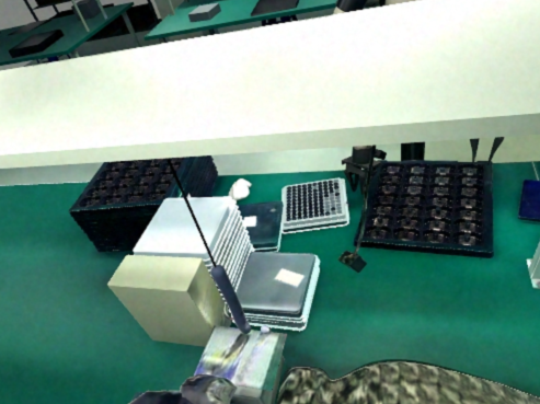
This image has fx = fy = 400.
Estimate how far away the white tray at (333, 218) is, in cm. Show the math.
Physical size ≈ 21.2 cm
Opposite edges: (282, 209), (347, 201)
Apparent size = √((347 − 282)² + (209 − 201)²) = 65 px
Depth = focal length × physical size / apparent size = 400 × 21.2 / 65 = 130.5 cm
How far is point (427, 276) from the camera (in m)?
1.048
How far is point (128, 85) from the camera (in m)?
0.642
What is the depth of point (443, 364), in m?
0.881
